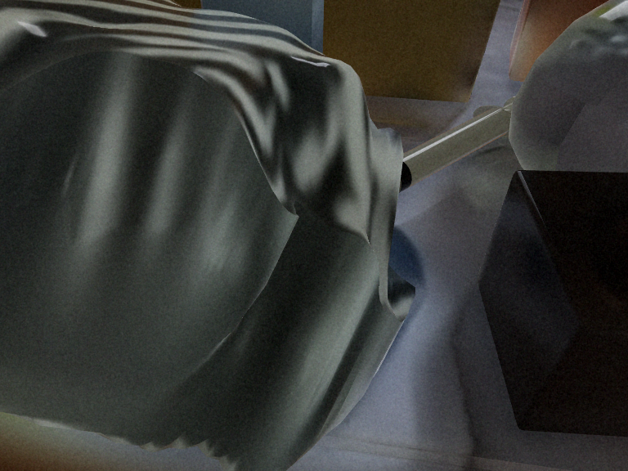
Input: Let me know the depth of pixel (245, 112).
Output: 8.6 centimetres
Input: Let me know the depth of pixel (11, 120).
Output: 7.8 centimetres
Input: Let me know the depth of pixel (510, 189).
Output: 17.4 centimetres
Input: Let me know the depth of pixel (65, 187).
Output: 8.4 centimetres
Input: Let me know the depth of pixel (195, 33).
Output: 10.1 centimetres
